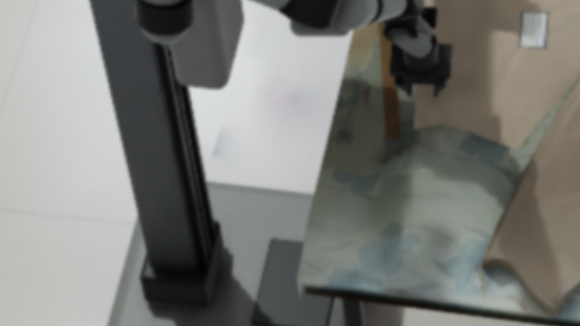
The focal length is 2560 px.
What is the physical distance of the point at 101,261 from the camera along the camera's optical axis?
5328mm

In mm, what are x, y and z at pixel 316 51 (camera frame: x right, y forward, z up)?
(59, 5596, 245)

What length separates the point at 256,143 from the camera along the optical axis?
17.938 feet

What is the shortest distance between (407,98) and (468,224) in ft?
0.917

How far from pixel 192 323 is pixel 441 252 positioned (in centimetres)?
91.8

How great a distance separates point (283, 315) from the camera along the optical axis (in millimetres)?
4975

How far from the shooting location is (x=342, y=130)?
4357 millimetres

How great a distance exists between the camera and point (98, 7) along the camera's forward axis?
4.299 metres

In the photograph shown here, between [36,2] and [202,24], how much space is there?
5.183 ft

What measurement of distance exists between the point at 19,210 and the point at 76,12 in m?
0.536

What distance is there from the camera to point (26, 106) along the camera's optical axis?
18.287 ft

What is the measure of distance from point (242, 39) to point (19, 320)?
83.2 cm

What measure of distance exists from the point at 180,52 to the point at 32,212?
120.3 centimetres

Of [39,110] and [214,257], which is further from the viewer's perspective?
[39,110]

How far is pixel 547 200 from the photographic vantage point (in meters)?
4.193

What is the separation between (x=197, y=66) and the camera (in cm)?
432.4

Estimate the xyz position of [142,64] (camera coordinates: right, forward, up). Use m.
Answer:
(-0.255, 4.412, 0.169)

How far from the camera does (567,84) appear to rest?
4.371 m

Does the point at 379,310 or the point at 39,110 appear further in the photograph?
the point at 39,110

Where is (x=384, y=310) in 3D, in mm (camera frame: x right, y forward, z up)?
(191, 5204, -299)
